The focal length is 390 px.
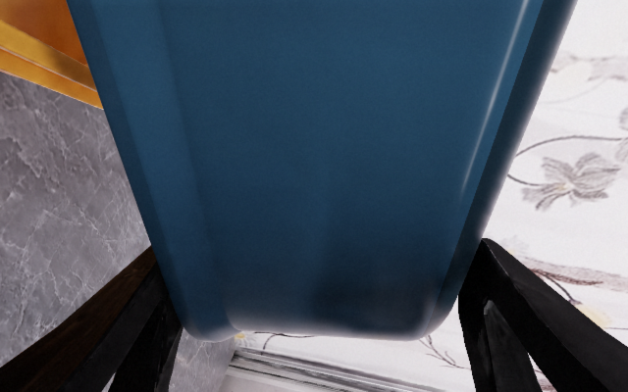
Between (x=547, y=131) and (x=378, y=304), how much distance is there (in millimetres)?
471

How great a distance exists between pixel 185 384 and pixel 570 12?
0.58 m

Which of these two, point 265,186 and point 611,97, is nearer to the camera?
point 265,186

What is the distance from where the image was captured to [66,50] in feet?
0.62

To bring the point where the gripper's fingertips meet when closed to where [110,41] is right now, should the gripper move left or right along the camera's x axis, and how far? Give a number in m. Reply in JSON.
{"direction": "left", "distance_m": 0.030}

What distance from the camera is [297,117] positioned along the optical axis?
6.1 centimetres

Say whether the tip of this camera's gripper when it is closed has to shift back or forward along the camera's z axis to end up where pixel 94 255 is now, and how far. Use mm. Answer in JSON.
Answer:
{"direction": "forward", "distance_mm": 184}

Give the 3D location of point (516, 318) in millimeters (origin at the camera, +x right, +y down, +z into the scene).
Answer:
(40, 24, 76)

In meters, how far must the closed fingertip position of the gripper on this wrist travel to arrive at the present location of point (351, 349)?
0.74

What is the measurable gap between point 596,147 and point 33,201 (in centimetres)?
55.6

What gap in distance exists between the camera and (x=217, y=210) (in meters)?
0.07

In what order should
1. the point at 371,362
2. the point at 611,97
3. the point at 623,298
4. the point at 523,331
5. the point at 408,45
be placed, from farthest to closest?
the point at 371,362
the point at 623,298
the point at 611,97
the point at 523,331
the point at 408,45

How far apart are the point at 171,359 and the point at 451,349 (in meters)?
0.73

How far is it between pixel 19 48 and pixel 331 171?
86mm

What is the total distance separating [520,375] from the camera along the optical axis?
0.09 meters

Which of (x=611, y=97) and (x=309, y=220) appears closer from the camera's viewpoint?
(x=309, y=220)

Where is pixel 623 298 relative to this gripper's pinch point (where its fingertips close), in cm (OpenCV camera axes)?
(45.7, 13.6, 47.9)

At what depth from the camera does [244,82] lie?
0.06 metres

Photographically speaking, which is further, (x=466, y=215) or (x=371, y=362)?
(x=371, y=362)

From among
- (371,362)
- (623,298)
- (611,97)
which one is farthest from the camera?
(371,362)

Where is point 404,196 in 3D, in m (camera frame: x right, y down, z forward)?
(0.016, 0.000, 0.070)

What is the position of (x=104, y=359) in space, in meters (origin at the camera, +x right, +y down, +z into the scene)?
(-0.035, 0.027, 0.065)

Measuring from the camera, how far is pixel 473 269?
9.8 centimetres

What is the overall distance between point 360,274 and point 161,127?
49mm

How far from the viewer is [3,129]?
0.641ft

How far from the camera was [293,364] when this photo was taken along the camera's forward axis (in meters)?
0.80

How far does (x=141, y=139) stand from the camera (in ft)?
0.20
